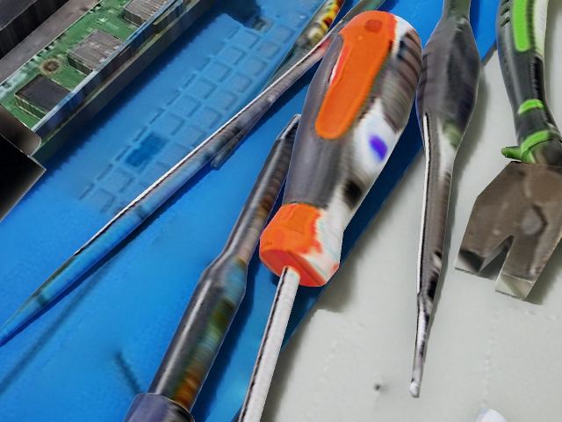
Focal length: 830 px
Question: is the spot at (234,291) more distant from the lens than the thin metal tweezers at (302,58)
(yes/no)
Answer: No.

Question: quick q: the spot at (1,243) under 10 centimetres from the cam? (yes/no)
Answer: No.

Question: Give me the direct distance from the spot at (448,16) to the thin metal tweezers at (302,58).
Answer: ~4 centimetres.

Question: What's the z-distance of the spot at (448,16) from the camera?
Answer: ~25 centimetres.

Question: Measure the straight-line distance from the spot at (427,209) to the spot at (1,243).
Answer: ~11 centimetres.

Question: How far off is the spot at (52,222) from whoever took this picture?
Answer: ~22 centimetres.

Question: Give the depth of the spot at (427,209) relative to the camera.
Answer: ~22 centimetres.

